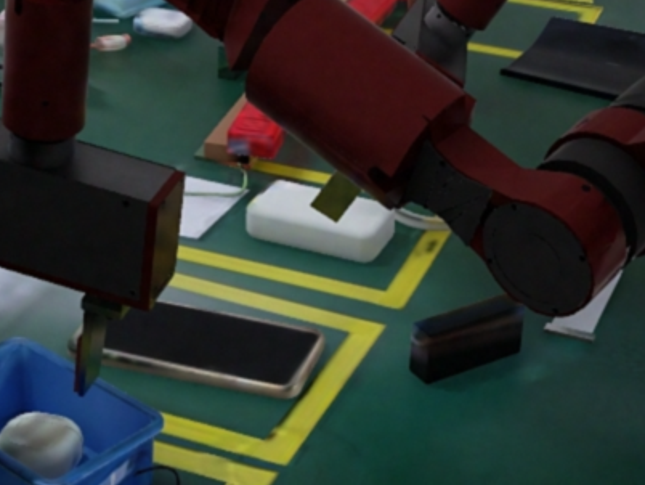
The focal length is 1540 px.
between the beige cased phone seen at (x=146, y=350) and point (x=275, y=137) which is further from camera

point (x=275, y=137)

Checking: how far is point (x=499, y=222) from my camera right now? No need to be exact.

74 cm

Give me the range from the camera to point (x=377, y=61). No need to be exact.

75 cm

Less than 30 cm between the lens and point (x=634, y=103)? Yes or no?

no

